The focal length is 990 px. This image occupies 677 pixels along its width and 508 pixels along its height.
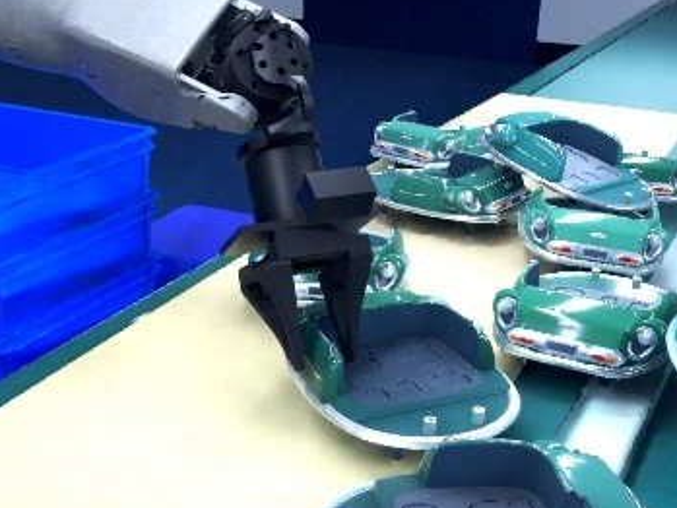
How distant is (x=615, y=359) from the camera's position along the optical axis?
737mm

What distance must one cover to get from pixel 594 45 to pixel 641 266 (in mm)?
1520

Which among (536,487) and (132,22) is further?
(132,22)

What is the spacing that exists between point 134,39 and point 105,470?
0.309 m

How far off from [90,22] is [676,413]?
54.2cm

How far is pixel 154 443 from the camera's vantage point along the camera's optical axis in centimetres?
68.1

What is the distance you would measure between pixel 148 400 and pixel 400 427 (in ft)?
0.661

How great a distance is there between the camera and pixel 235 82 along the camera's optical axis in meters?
0.707

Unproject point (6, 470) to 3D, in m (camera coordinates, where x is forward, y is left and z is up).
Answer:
(0.644, 0.219, -0.143)

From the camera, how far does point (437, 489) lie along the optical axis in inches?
23.03

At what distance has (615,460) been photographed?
0.686m

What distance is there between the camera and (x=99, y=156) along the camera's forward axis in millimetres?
1397

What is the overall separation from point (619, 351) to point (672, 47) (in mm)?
1792

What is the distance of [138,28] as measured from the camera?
726 millimetres

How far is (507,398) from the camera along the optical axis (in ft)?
2.272

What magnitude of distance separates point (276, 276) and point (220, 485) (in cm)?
14.3

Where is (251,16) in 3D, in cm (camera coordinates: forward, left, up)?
(73.4, 6.5, 17.6)

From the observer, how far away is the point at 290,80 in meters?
0.700

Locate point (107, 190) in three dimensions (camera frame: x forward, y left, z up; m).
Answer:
(1.433, 0.337, 0.092)
